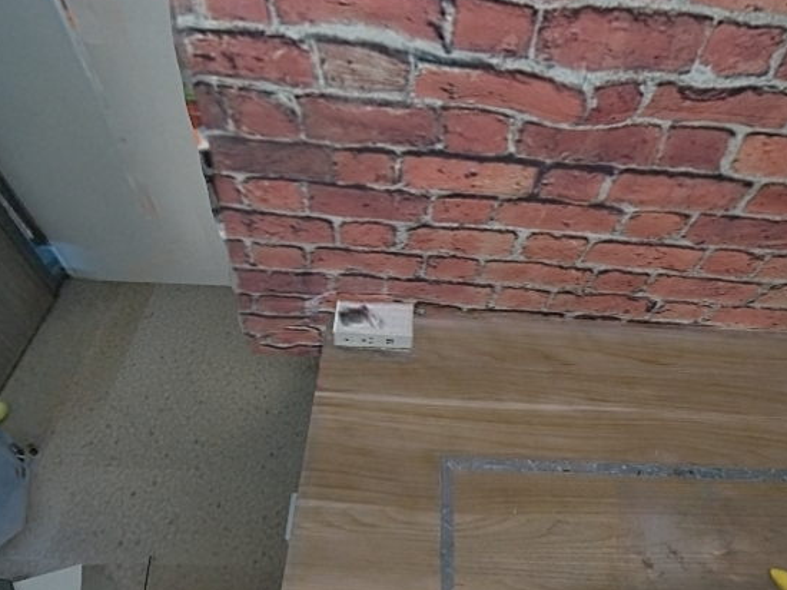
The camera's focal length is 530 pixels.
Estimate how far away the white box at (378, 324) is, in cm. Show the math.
True size ≈ 13.9 cm
Endpoints: (333, 322), (413, 326)
Size in pixels = sqrt((413 - 333)^2 + (326 - 322)^2) = 80 px
Depth = focal length * true size / size in pixels = 530 * 13.9 / 80 = 92.1 cm
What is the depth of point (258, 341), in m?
1.129
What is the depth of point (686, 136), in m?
0.705
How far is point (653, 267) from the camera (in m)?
0.886
